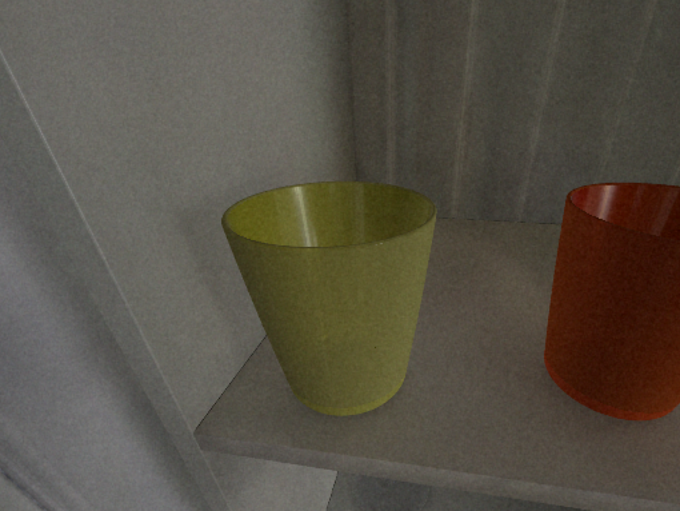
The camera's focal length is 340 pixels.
1. the depth at the orange plastic cup at (663,303), in centimetres?
9.0 cm
2. I'm checking: the yellow plastic cup at (331,340) further than 8 cm from the camera?
yes
3. Report the depth value at the surface at (286,92). Answer in centimetres.
21.8 cm
4. Can you tell me whether the surface at (30,419) or the surface at (40,66) is closer to the camera?
the surface at (40,66)
5. which is deeper the surface at (39,48) or the surface at (4,339)
the surface at (4,339)
6. In this picture, how far from the camera is the surface at (44,114), in centimetres?
10.0 cm
7. Measure the straight-line distance from the yellow plastic cup at (331,340) to the surface at (30,419). Answer in centimetres.
26.2 cm
